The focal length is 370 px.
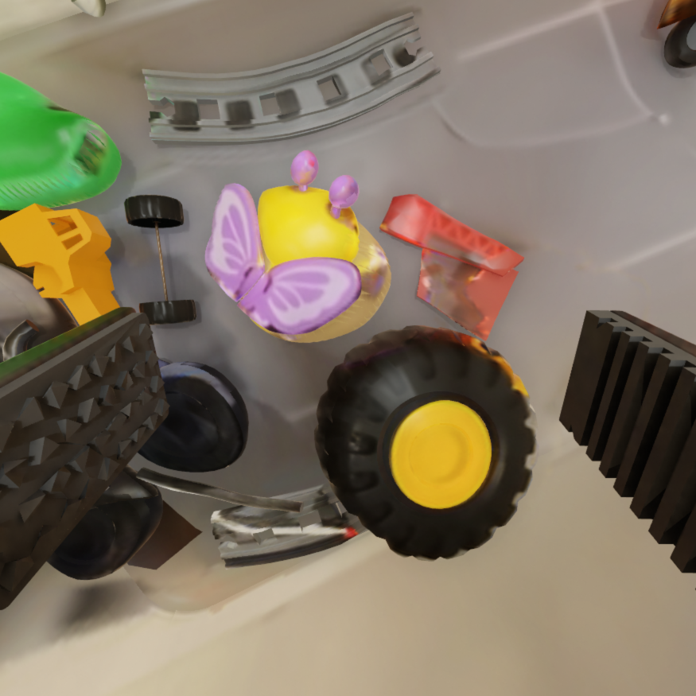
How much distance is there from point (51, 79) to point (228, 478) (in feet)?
0.557

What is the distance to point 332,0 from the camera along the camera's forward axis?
13.9 cm

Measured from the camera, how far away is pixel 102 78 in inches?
5.46

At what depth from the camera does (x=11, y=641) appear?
4.84 inches

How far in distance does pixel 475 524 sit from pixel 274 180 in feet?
0.500

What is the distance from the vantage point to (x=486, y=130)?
150mm

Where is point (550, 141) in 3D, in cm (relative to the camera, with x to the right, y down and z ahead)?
(9.0, -9.3, 15.4)

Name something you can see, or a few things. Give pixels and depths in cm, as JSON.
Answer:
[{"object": "butterfly toy", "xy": [282, 257], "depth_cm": 11.9}, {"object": "large black tyre", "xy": [467, 451], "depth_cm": 13.2}, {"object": "green rounded toy", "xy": [39, 148], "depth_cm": 11.5}]

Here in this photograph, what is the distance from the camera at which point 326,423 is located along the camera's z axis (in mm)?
137

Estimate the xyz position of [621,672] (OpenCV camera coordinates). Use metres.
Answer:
(0.072, 0.084, 0.097)

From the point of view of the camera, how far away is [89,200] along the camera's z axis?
0.144m

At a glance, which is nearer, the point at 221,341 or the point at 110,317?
the point at 110,317

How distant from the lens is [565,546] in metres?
0.134

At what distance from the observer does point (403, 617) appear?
135mm

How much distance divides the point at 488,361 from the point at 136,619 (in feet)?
0.574

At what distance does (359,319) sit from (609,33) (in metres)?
0.171

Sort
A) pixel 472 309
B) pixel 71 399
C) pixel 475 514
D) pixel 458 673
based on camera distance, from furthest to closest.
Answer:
pixel 472 309 → pixel 475 514 → pixel 458 673 → pixel 71 399

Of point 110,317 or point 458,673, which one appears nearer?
point 110,317
